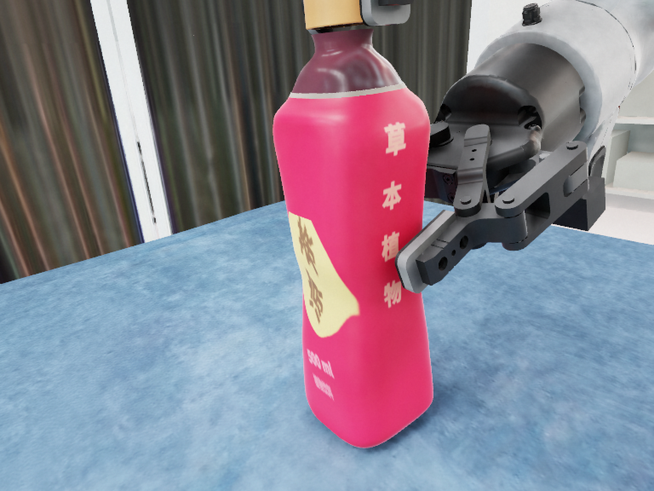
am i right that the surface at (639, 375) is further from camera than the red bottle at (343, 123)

yes

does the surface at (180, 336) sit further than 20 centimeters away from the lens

yes

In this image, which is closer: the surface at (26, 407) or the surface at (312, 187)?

the surface at (312, 187)

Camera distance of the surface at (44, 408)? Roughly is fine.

approx. 29 centimeters

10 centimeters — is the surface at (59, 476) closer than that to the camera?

no

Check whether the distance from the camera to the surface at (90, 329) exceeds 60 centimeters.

no

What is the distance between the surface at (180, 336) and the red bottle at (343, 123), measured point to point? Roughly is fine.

approx. 25 centimeters

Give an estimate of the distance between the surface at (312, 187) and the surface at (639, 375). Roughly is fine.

approx. 24 centimeters

